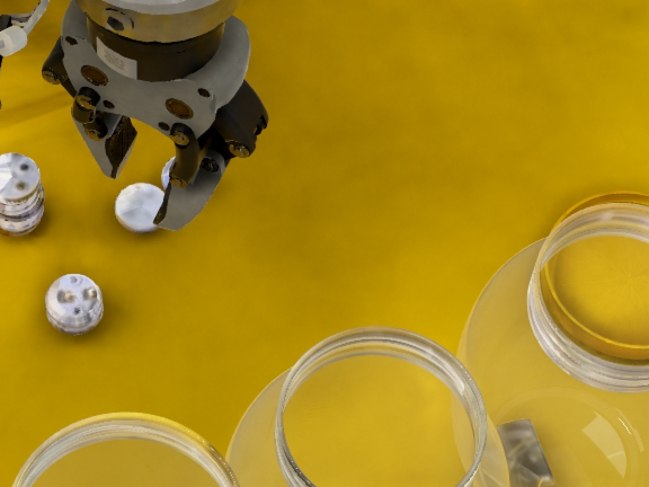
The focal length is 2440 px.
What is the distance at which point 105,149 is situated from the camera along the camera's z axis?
1083 mm

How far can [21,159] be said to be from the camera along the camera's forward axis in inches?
44.28

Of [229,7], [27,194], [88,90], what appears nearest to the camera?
[229,7]

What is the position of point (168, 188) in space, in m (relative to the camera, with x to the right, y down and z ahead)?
(-0.068, -0.024, 1.062)

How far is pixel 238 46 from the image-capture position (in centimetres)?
100.6

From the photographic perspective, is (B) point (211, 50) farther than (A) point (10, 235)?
No

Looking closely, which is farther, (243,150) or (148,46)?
(243,150)

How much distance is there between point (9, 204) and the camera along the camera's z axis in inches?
44.07

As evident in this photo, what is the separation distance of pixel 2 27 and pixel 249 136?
11.5 cm

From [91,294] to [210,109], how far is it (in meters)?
0.140

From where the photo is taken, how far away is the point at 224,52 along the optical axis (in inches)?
39.44

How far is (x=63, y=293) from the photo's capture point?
1107 mm

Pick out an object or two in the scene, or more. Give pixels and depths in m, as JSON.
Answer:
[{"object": "silvery-white round disc", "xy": [69, 304], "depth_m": 1.104}]

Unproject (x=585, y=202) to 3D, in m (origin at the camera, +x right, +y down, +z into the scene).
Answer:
(0.124, -0.020, 1.164)

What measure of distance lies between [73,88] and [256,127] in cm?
8.4

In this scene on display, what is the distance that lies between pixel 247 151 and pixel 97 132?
7.1 cm

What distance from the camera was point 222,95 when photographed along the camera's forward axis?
1002mm

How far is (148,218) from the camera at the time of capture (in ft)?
3.759
